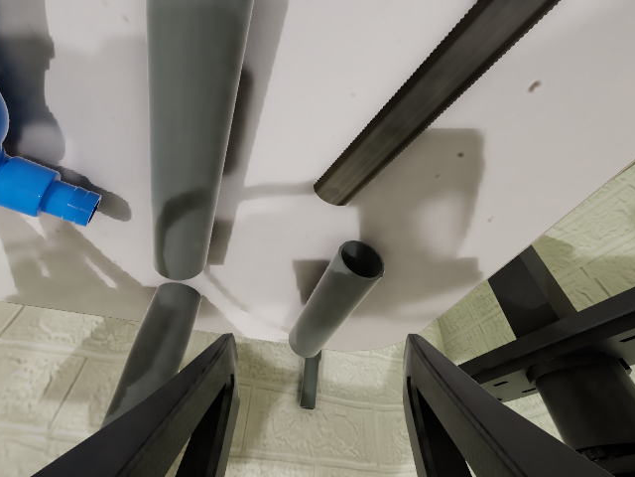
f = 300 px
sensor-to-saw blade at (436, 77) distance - 10.3 cm
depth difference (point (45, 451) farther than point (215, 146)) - 16.8 cm
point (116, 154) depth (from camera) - 12.4 cm
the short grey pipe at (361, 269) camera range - 17.3 cm
